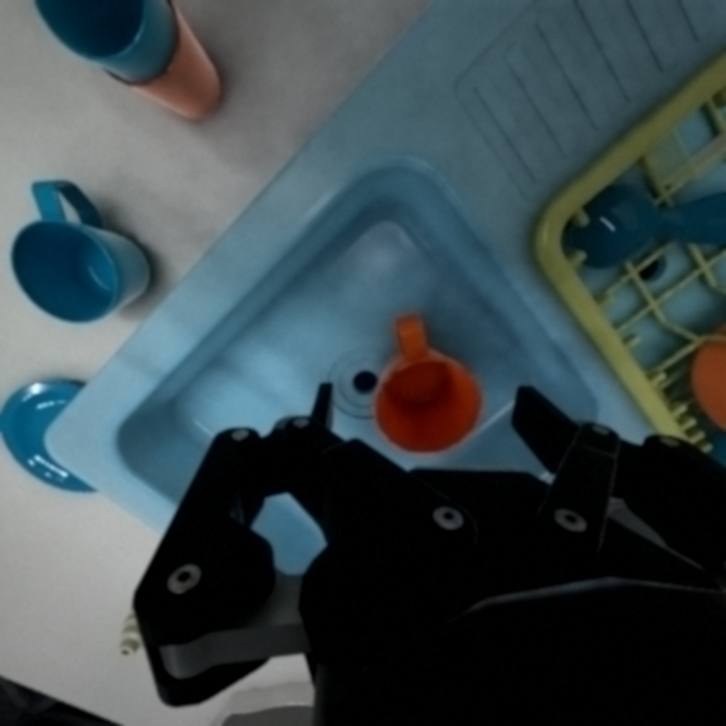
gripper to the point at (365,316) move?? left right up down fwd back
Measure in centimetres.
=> Left by 2.7 cm, up by 2.8 cm and forward by 4.6 cm
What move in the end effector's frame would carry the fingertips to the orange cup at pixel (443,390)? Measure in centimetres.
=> Right by 2.3 cm, down by 1.8 cm and forward by 4.0 cm
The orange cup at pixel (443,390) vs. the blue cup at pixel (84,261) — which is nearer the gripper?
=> The orange cup
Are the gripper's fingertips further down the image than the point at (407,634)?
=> No
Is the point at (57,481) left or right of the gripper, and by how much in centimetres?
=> Left by 27.1 cm
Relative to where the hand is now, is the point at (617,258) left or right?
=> Right
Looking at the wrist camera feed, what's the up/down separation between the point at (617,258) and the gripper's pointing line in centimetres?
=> Up by 6.2 cm
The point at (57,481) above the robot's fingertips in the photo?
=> No
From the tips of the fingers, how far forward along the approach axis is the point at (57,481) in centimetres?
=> Roughly 6.9 cm
